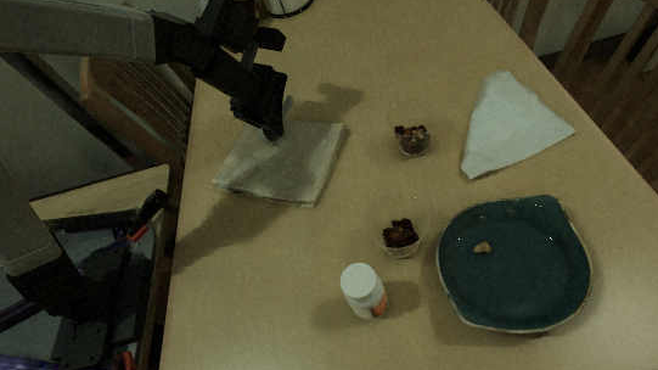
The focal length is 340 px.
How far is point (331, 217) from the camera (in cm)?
56.7
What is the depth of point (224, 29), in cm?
48.6
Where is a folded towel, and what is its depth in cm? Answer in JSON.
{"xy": [260, 174], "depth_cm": 63.6}
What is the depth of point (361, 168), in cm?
61.0
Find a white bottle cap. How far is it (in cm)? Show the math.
Location: (359, 280)
Opposite edges: (340, 282), (378, 282)
Apparent size = 378 - 340 = 38 px
Real size ≈ 4.5 cm
Distance = focal length × real size / apparent size = 340 × 4.5 / 38 = 40.3 cm
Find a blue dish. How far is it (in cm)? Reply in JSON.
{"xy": [527, 231], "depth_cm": 47.2}
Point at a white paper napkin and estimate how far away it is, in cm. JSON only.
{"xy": [501, 143], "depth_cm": 56.7}
